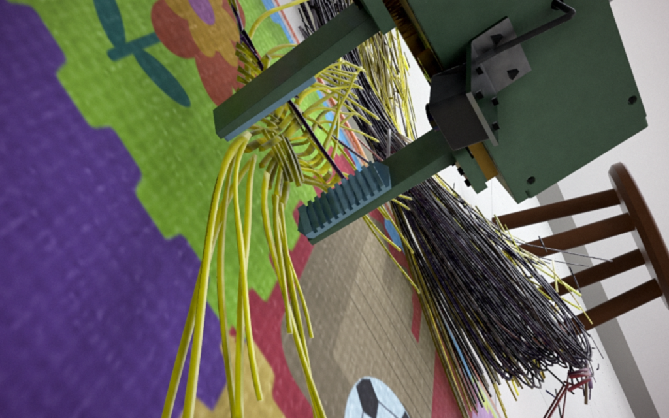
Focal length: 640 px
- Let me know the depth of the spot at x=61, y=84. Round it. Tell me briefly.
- Looking through the camera, the spot at x=61, y=84 is about 27 centimetres away.
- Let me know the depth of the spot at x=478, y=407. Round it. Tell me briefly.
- Looking through the camera, the spot at x=478, y=407 is about 66 centimetres away.
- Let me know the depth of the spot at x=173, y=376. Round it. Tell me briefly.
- Looking through the camera, the spot at x=173, y=376 is about 19 centimetres away.
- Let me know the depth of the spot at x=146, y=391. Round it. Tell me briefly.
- Looking through the camera, the spot at x=146, y=391 is about 25 centimetres away.
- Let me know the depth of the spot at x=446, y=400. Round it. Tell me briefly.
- Looking through the camera, the spot at x=446, y=400 is about 57 centimetres away.
